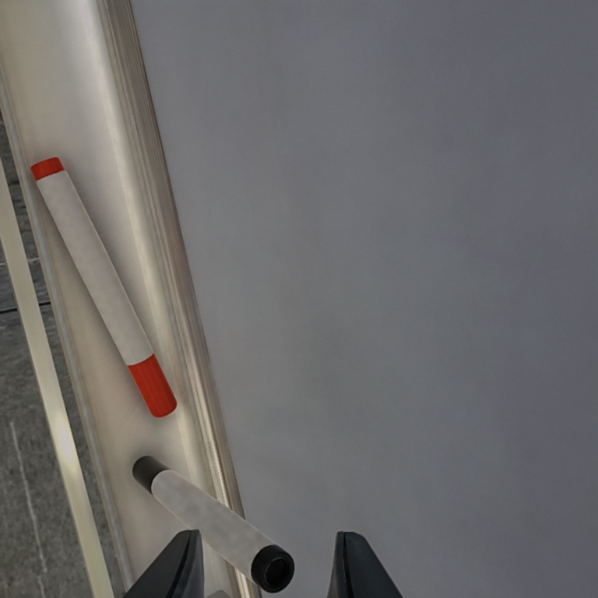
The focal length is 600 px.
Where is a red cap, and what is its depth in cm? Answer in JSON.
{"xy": [157, 390], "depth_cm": 21.8}
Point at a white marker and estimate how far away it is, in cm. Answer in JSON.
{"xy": [92, 276], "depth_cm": 20.5}
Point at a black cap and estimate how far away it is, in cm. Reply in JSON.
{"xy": [145, 475], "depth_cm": 21.1}
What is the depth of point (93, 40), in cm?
21.4
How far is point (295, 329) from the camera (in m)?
0.16
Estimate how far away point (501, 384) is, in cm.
10.7
